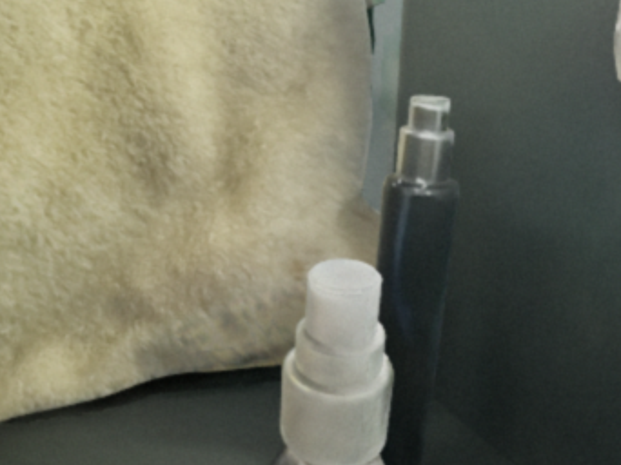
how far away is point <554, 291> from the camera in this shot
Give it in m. I'd estimate 0.223 meters.
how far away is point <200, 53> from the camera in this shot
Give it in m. I'd estimate 0.274 meters.
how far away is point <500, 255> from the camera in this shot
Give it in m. I'd estimate 0.244 meters.
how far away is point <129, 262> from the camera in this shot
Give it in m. I'd estimate 0.281 meters.
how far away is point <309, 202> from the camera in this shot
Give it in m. I'd estimate 0.283 meters.
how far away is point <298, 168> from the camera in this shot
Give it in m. I'd estimate 0.281 meters.
